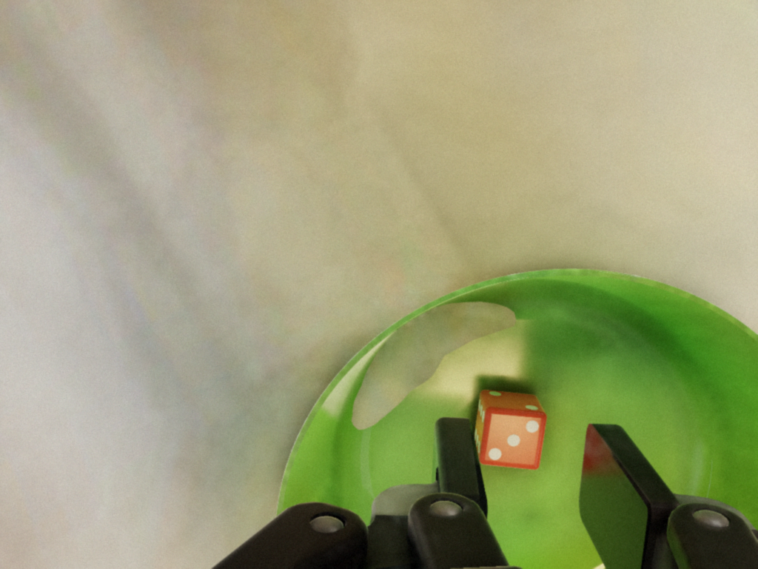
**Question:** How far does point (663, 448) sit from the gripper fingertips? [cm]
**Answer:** 6.3cm.

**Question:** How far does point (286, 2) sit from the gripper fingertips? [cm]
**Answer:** 11.8cm.

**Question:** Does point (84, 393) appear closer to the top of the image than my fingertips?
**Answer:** Yes.

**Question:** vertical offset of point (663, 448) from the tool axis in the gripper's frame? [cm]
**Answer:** 1.5cm down.

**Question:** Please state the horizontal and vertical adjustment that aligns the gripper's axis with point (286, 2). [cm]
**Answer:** 5.4cm left, 9.8cm up.

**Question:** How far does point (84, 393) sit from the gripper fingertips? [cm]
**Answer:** 10.8cm.

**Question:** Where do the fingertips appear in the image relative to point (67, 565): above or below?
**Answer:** Above.

